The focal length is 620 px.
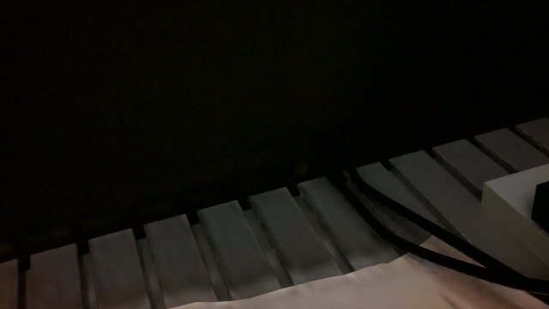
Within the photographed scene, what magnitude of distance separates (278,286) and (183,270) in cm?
6.6

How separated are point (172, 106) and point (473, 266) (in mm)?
227

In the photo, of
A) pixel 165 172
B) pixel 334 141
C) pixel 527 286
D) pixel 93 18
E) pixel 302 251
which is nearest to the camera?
pixel 527 286

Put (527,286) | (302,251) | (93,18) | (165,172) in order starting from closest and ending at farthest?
(527,286) < (93,18) < (302,251) < (165,172)

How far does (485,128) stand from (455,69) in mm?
74

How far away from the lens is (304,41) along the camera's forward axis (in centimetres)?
44.6

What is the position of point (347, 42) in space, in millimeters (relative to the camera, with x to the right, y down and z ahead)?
(54, -83, 458)

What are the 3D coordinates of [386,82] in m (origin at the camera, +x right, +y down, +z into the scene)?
(0.088, -0.056, 0.487)

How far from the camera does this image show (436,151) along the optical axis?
505 mm

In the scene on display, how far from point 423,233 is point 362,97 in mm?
124

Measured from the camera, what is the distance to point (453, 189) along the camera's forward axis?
18.05 inches

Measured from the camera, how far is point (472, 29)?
489mm

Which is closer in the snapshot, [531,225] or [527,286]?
[527,286]

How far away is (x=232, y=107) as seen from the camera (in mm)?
453

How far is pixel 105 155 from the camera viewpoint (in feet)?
1.44

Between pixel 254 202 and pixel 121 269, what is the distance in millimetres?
109

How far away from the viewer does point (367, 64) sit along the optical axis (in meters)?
0.47

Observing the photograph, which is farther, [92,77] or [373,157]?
[373,157]

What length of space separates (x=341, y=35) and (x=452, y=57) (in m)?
0.10

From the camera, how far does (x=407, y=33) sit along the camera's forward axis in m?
0.47

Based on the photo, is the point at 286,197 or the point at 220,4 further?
the point at 286,197

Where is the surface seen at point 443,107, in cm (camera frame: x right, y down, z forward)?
(14.1, -3.9, 51.9)

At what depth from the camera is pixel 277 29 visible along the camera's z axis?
1.424 feet
